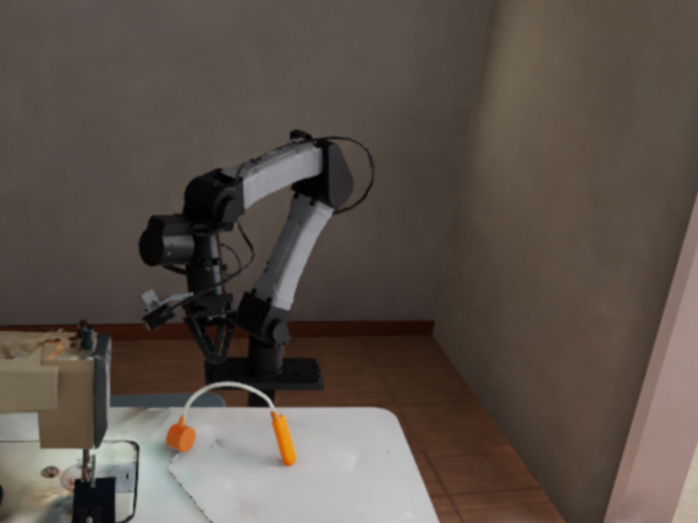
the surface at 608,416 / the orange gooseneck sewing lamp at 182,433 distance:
1.48 m
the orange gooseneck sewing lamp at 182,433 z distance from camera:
1.35 m
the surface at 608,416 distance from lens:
2.45 m
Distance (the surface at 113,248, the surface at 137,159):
0.36 m
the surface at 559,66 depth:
2.69 m
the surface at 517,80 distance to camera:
2.96 m
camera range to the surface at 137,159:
3.08 m
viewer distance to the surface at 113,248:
3.20 m
